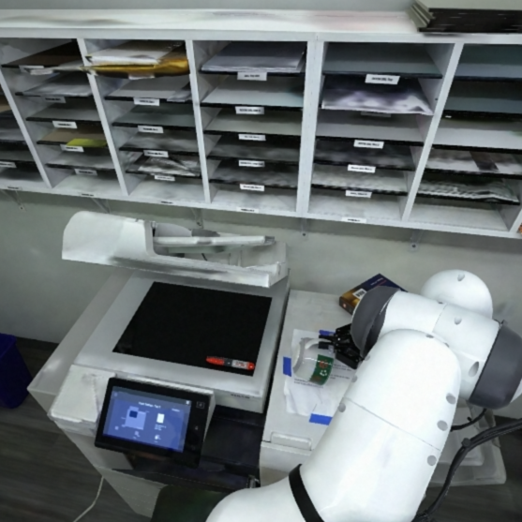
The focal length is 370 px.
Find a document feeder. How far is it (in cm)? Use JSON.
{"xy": [141, 236], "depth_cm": 90.6}
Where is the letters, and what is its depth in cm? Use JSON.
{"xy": [135, 54], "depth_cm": 78.8}
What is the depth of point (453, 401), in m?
0.383
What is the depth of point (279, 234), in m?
1.399
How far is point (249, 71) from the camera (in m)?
0.771
